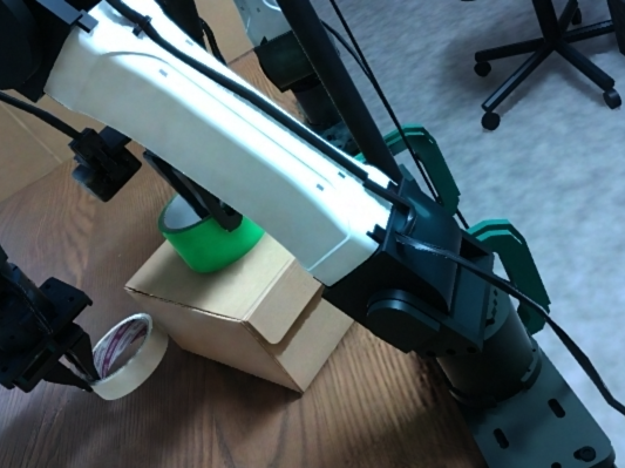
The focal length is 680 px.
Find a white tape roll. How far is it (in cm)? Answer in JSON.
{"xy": [107, 346], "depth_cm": 72.0}
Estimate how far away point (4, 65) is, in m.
0.331
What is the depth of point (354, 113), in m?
0.611
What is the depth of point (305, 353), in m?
0.582
